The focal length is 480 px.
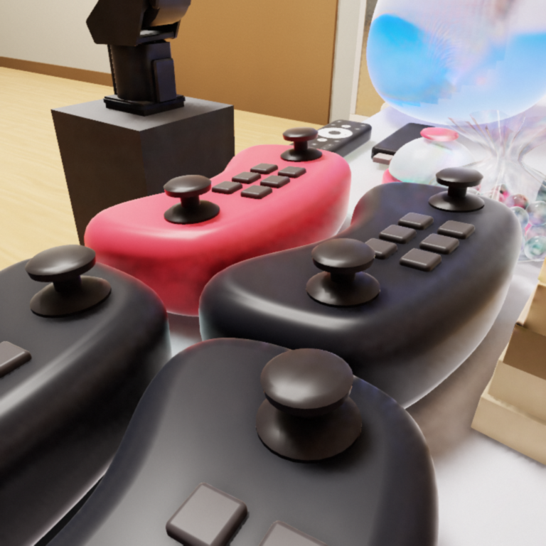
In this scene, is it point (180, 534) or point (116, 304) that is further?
point (116, 304)

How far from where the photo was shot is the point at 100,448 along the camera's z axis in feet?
0.421

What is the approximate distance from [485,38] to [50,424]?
405 millimetres

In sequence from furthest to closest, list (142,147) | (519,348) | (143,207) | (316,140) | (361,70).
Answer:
(361,70), (142,147), (316,140), (143,207), (519,348)

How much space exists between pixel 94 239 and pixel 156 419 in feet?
0.378

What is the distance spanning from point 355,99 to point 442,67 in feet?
4.259

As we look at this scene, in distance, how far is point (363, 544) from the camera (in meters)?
0.083

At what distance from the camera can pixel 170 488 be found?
0.096m

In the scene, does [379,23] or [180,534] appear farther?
[379,23]

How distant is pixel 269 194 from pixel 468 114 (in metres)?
0.279

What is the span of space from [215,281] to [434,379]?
81 millimetres

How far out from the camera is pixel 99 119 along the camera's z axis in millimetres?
487

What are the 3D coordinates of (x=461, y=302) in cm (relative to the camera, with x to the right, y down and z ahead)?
(6.0, 0.9, 15.5)

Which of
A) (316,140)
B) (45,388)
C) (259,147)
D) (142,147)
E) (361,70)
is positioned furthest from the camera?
(361,70)

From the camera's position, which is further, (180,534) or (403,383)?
(403,383)

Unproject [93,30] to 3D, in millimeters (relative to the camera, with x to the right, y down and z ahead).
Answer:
(-174, -235, 468)

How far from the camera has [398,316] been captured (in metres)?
0.144

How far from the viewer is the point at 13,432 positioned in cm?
10.5

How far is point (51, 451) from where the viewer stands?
0.367 ft

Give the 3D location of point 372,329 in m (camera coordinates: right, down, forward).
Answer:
(0.029, 0.016, 0.140)

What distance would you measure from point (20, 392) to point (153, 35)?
18.32 inches

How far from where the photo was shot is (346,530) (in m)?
0.086

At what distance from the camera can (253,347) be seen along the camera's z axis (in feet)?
0.450
